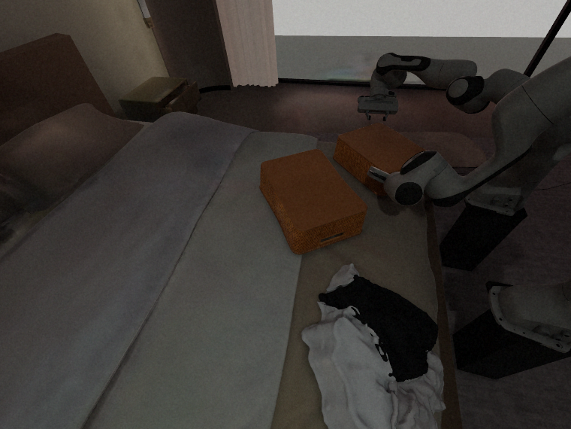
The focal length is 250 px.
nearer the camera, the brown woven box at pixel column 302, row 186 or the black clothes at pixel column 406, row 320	The black clothes.
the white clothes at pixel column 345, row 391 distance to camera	57.1 centimetres.
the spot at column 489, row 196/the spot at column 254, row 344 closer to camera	The spot at column 254, row 344.
